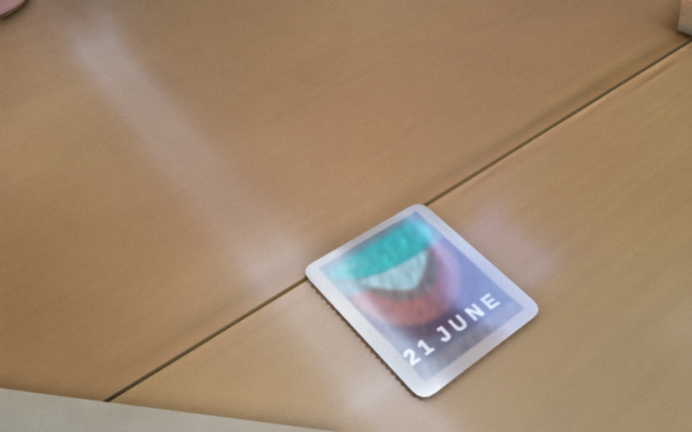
the point at x=262, y=428 depth value: 19.0 cm
depth at the point at x=440, y=339: 20.8 cm
the point at x=408, y=221 depth: 24.3 cm
distance camera to the point at x=195, y=422: 19.3 cm
point-to-point distance the point at x=195, y=422–the point at x=408, y=221: 10.3 cm
estimated 3D distance, the point at x=392, y=321 to the point at x=18, y=0: 29.6 cm
